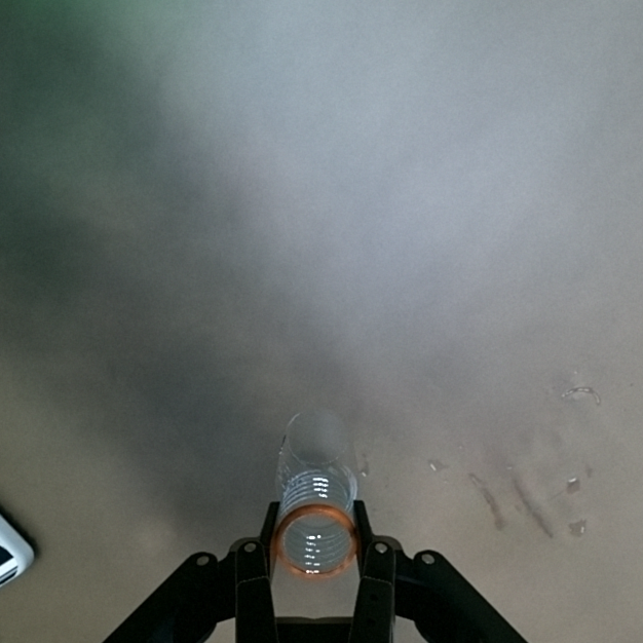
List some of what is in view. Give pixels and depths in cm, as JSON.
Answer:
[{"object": "clear glass bottle", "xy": [305, 470], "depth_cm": 18.2}]

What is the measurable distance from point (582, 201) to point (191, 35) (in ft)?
1.217

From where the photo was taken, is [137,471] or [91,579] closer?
[137,471]

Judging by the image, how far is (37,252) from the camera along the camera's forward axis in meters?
0.280

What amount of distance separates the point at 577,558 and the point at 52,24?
0.728 m

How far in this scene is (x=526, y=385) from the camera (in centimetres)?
30.3

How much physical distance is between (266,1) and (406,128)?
0.504ft

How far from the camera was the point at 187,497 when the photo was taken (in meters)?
0.324

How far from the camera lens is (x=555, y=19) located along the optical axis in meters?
0.248

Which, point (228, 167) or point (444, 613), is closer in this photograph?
point (444, 613)

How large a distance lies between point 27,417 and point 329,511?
1.130 ft

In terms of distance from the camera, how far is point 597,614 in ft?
1.153

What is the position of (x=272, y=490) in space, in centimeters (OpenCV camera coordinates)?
(-5.3, 18.1, 32.3)

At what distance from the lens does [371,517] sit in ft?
1.079

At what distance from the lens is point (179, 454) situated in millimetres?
316

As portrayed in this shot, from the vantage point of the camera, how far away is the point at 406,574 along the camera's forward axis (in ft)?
0.404

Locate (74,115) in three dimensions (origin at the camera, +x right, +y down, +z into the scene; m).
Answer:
(-0.216, -0.180, 0.259)

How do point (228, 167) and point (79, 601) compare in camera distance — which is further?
point (79, 601)
